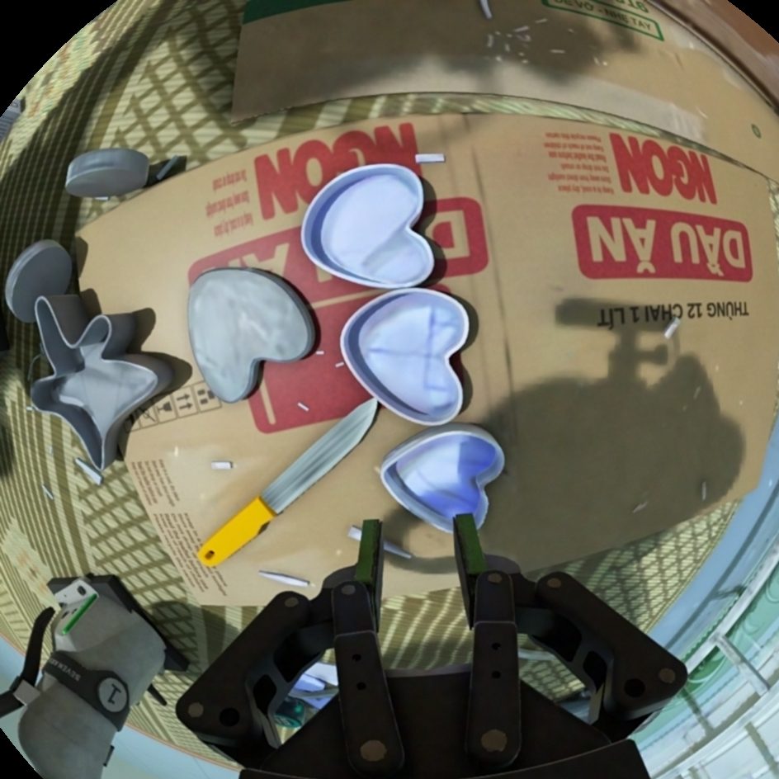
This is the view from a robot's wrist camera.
Input: How much up-down offset separates the white heart mould at pixel (352, 248) from the TCP's approach line in the tool frame?
Output: up by 5.2in
Input: In this wrist-cam shot, is the yellow handled knife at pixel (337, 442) on the left or the right side of the fingers?
Output: left
Input: How much farther forward along the gripper's pointing direction is the thick grey rounded slab at pixel (120, 179) than the fingertips?
Output: about 3.0in
Input: how far do my fingers have to go to hit the grey heart shaped slab at pixel (233, 313), each way
Output: left by 4.5in, then up by 3.8in, then forward by 3.7in
Input: Tell me the horizontal and vertical moves to align the end effector with the thick grey rounded slab at pixel (120, 179).
Output: left by 8.1in, then up by 8.3in
Input: My fingers need to get to the grey star shaped mold at pixel (92, 398). Left or right, up or down, forward or back, by how much each?
Output: left by 10.8in, then up by 1.8in, then forward by 3.7in
Input: How do I reposition the tool tip sideways and up or down so it's aimed at point (245, 361)?
Output: left by 4.3in, then up by 2.6in
Input: Say how the jaws should travel, in their own frame, to arrive at point (197, 436).
Output: left by 6.5in, then up by 0.4in, then forward by 4.0in
